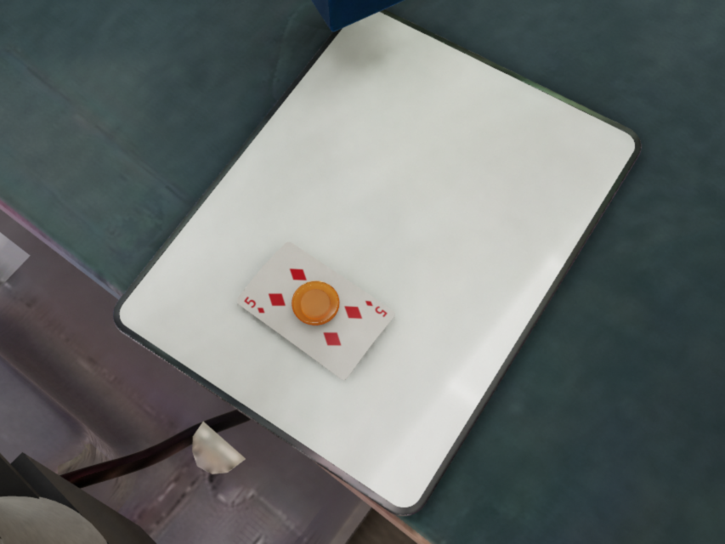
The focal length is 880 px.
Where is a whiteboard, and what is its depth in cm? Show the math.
Location: (432, 220)
Edges: (244, 143), (530, 333)
Size in the image = √((530 − 244)² + (333 − 143)²) = 343 px
Physical size ≈ 23.1 cm
Distance = focal length × physical size / size in the image = 880 × 23.1 / 343 = 59.3 cm
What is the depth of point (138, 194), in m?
0.611
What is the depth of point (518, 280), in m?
0.562
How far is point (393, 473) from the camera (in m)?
0.518
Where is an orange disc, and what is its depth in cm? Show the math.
Location: (319, 295)
Edges: (299, 286), (332, 319)
Size in the image = √((332 − 299)² + (319 − 286)²) = 47 px
Physical size ≈ 3.0 cm
Distance = focal length × physical size / size in the image = 880 × 3.0 / 47 = 56.2 cm
